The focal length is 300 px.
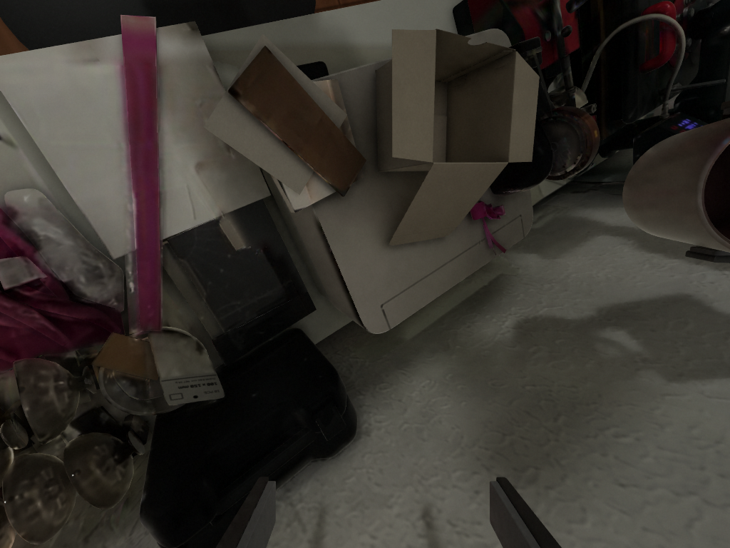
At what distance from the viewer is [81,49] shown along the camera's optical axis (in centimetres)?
31.4

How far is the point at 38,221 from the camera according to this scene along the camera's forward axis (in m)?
0.346

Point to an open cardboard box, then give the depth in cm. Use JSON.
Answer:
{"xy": [457, 143], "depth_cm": 39.7}

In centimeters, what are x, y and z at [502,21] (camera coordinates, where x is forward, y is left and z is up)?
(51.5, -23.2, 42.7)

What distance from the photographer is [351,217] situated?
14.53 inches

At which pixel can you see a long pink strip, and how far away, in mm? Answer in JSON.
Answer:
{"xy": [137, 268], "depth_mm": 367}

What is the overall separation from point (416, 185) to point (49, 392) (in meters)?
0.478

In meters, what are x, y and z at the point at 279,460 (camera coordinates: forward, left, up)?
(0.340, 0.096, -0.208)

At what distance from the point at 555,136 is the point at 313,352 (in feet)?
1.418

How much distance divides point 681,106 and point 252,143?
95.8 cm

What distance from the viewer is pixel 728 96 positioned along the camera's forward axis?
2.103 feet

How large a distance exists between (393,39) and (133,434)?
556mm

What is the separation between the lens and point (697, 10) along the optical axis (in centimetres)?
62.4

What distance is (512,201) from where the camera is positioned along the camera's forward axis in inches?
19.86

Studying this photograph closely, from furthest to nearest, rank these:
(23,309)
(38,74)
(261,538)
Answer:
1. (23,309)
2. (38,74)
3. (261,538)

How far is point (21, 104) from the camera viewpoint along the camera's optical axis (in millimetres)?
302

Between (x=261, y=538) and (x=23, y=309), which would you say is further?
(x=23, y=309)

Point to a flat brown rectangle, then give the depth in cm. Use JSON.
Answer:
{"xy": [279, 110], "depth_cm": 28.4}

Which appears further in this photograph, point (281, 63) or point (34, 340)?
point (34, 340)

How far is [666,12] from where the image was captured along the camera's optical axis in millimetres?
553

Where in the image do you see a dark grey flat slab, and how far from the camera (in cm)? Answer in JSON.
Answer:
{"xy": [228, 280], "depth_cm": 42.9}
